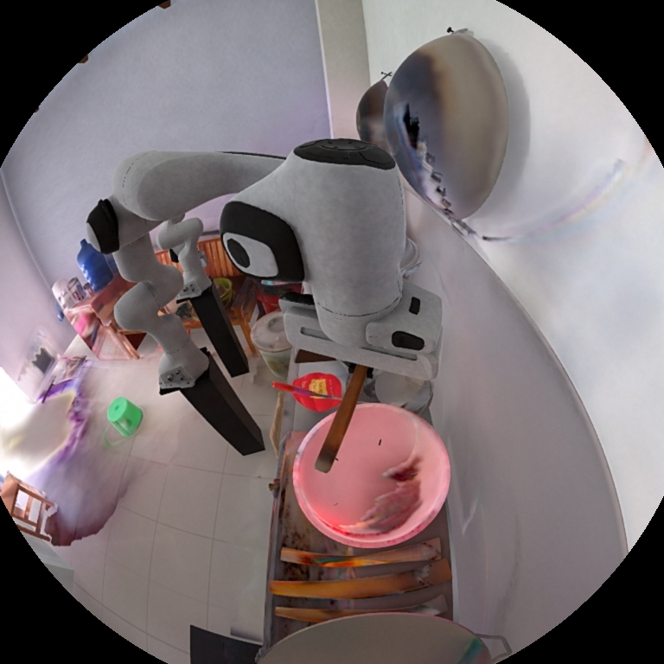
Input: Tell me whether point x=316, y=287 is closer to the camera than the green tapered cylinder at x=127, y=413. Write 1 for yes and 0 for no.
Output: 1
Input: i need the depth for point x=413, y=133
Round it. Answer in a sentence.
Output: Point x=413, y=133 is at a depth of 25 cm.
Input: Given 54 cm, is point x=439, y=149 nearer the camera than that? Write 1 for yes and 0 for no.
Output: 1
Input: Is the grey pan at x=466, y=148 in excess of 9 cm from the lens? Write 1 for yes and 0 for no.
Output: 1
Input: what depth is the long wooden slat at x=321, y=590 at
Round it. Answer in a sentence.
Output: Seen from the camera, the long wooden slat at x=321, y=590 lies at a depth of 28 cm.
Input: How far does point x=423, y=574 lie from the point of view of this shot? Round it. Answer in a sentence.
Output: The camera is separated from point x=423, y=574 by 29 cm.
